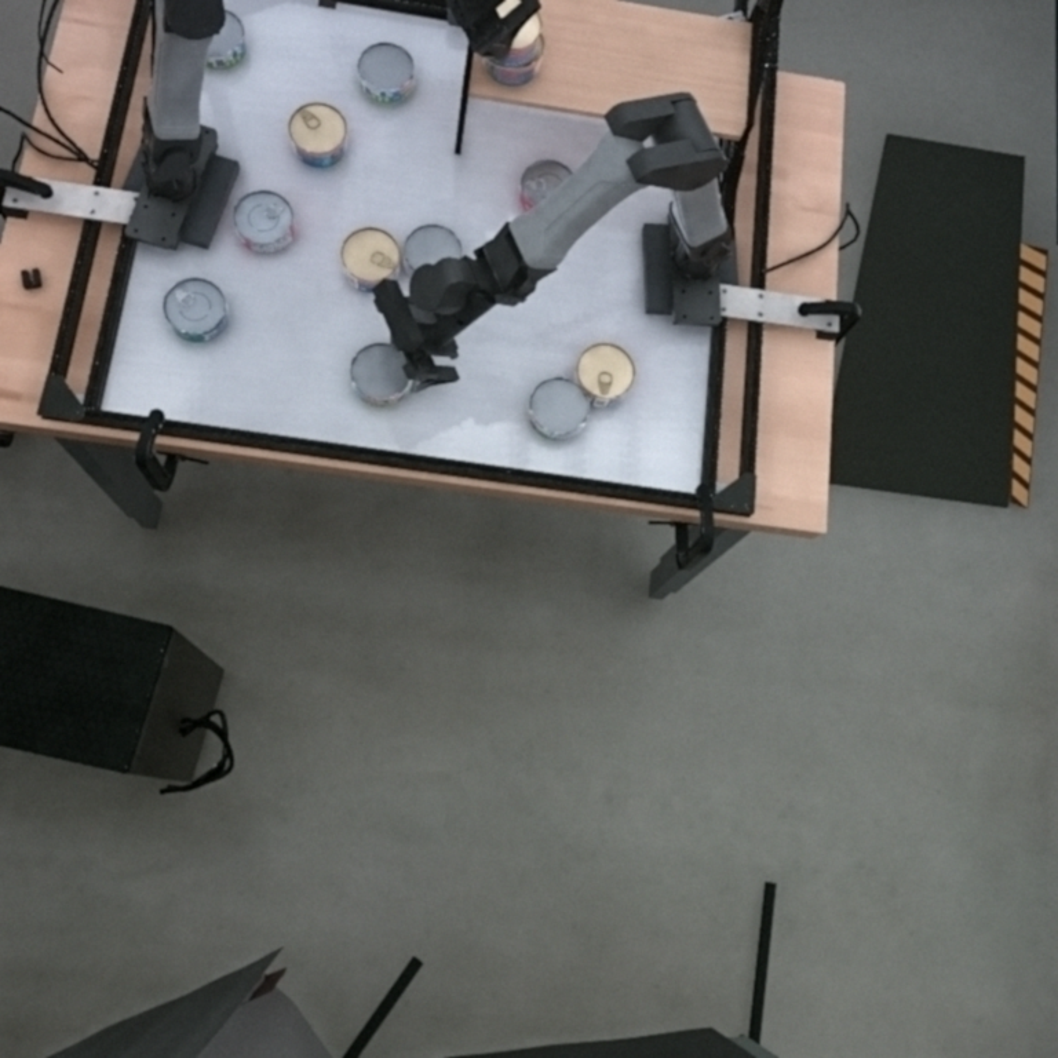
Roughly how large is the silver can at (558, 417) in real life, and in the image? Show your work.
Real span: about 9.0 cm
Edges: (558, 377), (558, 440)
Span in pixels = 440 - 377 = 63 px
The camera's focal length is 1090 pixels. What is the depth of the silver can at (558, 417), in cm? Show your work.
Depth = focal length * real span / span in pixels = 1090 * 9.0 / 63 = 155.7 cm
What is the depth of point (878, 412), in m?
2.540
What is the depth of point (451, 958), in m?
2.147
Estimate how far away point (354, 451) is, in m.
1.507
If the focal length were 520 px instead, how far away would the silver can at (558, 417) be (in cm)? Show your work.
Depth = focal length * real span / span in pixels = 520 * 9.0 / 63 = 74.3 cm
